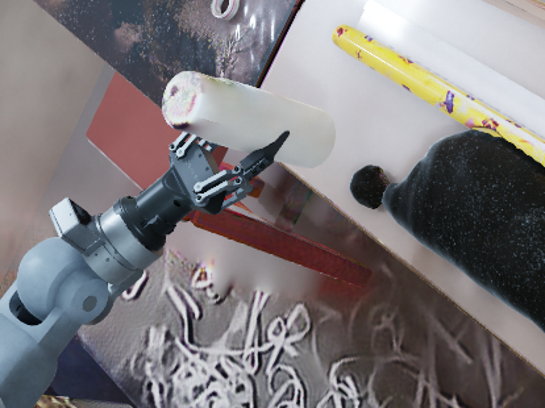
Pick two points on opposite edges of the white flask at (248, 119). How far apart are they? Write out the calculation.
True size ~ 6.7 cm
Opposite edges: (239, 149), (258, 88)
Size in pixels = sqrt((258 - 239)**2 + (149 - 88)**2) = 64 px
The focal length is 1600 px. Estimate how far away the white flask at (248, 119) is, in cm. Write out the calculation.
Depth = focal length * true size / size in pixels = 1600 * 6.7 / 64 = 167.5 cm
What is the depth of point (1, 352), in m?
1.669
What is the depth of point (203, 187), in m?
1.660
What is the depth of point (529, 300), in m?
1.555
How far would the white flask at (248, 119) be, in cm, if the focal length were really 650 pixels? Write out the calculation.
Depth = focal length * true size / size in pixels = 650 * 6.7 / 64 = 68.0 cm
